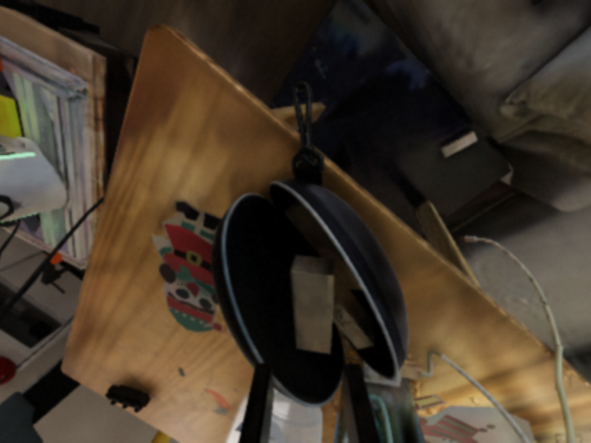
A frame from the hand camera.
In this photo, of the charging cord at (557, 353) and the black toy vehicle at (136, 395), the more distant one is the black toy vehicle.
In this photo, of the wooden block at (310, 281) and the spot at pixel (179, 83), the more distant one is the spot at pixel (179, 83).
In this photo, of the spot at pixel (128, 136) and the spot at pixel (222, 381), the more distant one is the spot at pixel (222, 381).
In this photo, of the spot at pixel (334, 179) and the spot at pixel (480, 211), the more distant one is the spot at pixel (480, 211).
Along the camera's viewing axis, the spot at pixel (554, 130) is 47.6 centimetres out.
